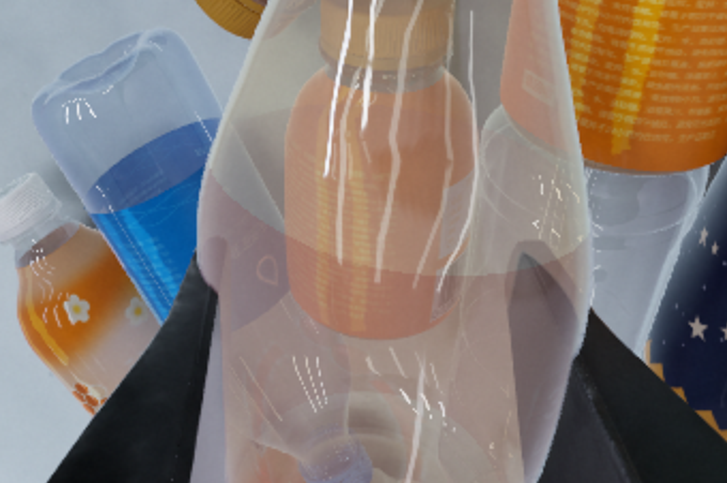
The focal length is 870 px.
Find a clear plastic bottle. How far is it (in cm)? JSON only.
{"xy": [347, 223], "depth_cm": 12.1}
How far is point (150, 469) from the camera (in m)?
0.117
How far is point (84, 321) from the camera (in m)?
0.375
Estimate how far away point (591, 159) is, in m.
0.222
